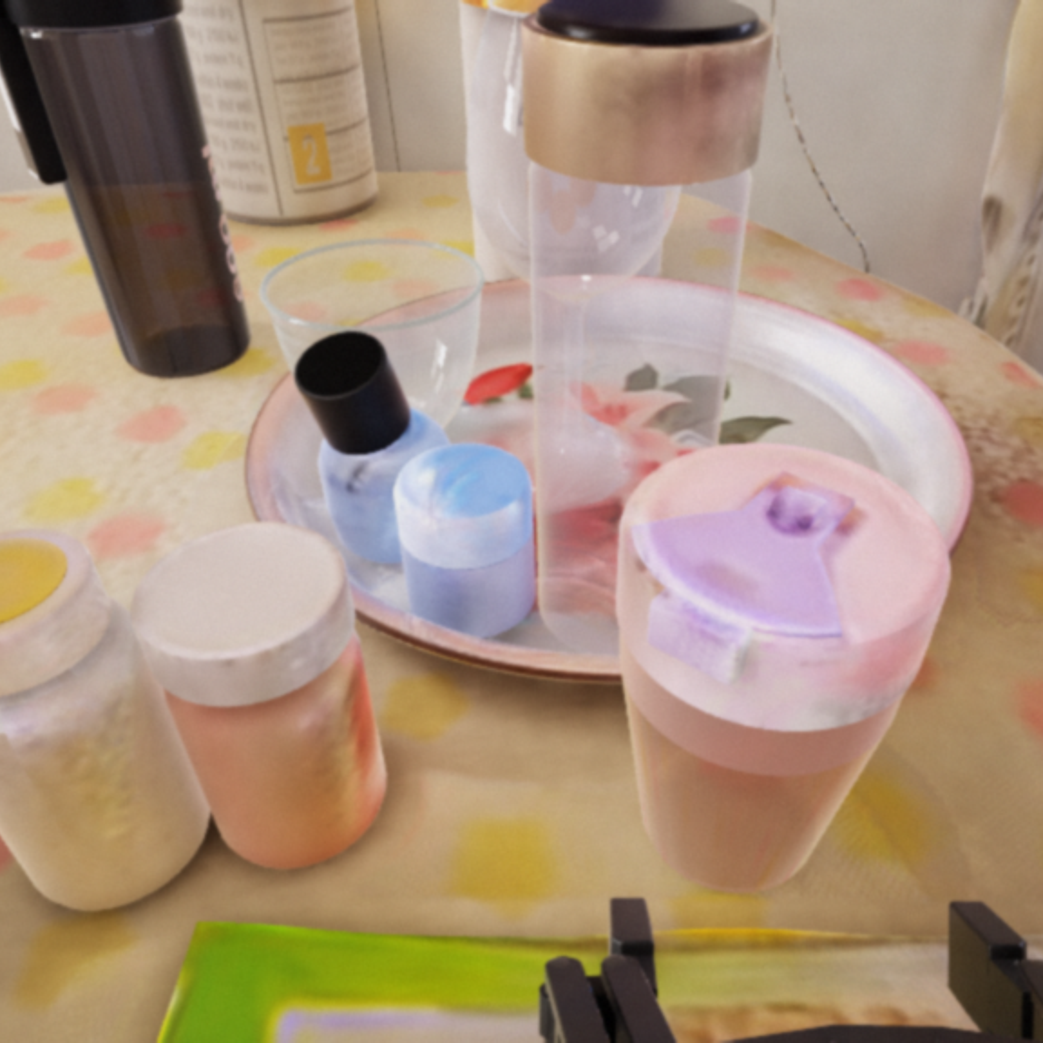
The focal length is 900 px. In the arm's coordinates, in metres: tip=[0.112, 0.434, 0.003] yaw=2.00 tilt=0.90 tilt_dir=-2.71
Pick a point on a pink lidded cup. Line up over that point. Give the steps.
Pink lidded cup: at (754, 813)
Spot straight below the gripper: below the picture
Error right in the picture ≈ -0.001 m
Error up in the picture ≈ 0.040 m
Picture right, in the arm's axes = (cos(yaw), sin(yaw)) = (cos(2.00), sin(2.00)) = (-0.416, 0.909)
Picture up, in the arm's axes = (-sin(yaw), cos(yaw)) = (-0.909, -0.416)
Move = error right * picture right + error up * picture up = -0.001 * (-0.416, 0.909) + 0.040 * (-0.909, -0.416) = (-0.036, -0.018) m
Target = tip + move = (0.112, 0.434) + (-0.036, -0.018) = (0.076, 0.416) m
Distance to move = sqrt((-0.036)^2 + (-0.018)^2) = 0.040 m
Lined up before moving (within 0.02 m)? 0.040 >= 0.02, so no
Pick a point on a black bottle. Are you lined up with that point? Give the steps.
Black bottle: at (118, 153)
Spot straight below the gripper: below the picture
Error right in the picture ≈ -0.262 m
Error up in the picture ≈ 0.339 m
Picture right, in the arm's axes = (cos(yaw), sin(yaw)) = (cos(2.00), sin(2.00)) = (-0.416, 0.909)
Picture up, in the arm's axes = (-sin(yaw), cos(yaw)) = (-0.909, -0.416)
Move = error right * picture right + error up * picture up = -0.262 * (-0.416, 0.909) + 0.339 * (-0.909, -0.416) = (-0.199, -0.379) m
Target = tip + move = (0.112, 0.434) + (-0.199, -0.379) = (-0.087, 0.055) m
Distance to move = sqrt((-0.199)^2 + (-0.379)^2) = 0.428 m
Lined up (within 0.02 m)? 0.428 >= 0.02, so no
